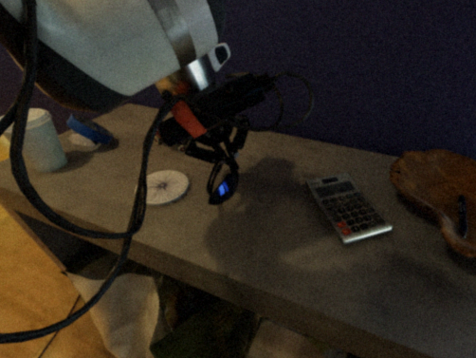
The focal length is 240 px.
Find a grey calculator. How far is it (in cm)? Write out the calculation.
Position in the image: (334, 203)
Endpoints: (325, 176), (369, 239)
Span in the image = sqrt((369 - 325)^2 + (239 - 176)^2) = 77 px
Real span: about 14.3 cm
Distance from the camera = focal length * real span / span in the image = 240 * 14.3 / 77 = 44.6 cm
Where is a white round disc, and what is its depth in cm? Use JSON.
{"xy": [164, 189], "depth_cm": 47.3}
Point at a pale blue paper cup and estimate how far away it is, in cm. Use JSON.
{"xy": [41, 137], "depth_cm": 47.4}
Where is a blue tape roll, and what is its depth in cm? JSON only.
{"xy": [77, 122], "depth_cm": 53.9}
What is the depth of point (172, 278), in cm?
79.6
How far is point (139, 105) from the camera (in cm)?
81.4
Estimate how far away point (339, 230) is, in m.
0.398
